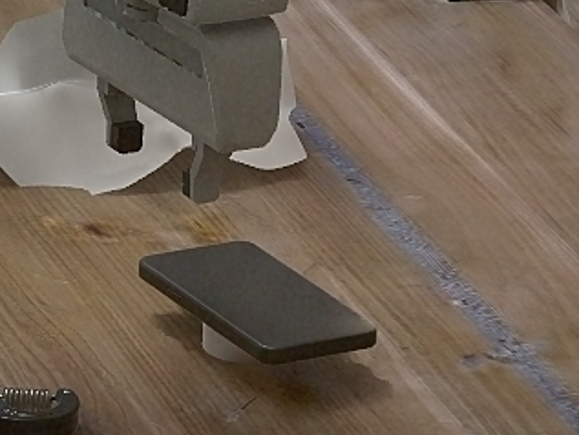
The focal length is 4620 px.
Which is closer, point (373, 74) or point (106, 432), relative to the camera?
point (106, 432)

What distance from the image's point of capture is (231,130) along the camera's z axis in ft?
8.752

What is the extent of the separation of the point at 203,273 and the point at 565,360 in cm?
23.3

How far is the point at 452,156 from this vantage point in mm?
3223

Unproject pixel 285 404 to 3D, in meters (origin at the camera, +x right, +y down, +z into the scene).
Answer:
(-0.002, 0.113, 2.800)

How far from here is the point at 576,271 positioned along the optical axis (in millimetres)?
3030

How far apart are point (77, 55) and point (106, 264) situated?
0.765 feet

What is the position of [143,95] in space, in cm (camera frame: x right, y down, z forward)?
(-8.7, -7.2, 274.3)

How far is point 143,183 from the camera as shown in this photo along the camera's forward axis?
3.144 metres

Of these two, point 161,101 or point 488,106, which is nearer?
point 161,101

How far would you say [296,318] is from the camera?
283.0 centimetres

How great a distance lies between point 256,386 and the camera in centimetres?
282.5

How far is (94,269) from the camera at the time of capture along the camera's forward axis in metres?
2.992

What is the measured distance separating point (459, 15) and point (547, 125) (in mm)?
245

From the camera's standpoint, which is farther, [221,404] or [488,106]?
[488,106]

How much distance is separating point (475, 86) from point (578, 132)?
112 millimetres

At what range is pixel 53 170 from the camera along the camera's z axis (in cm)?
313.6
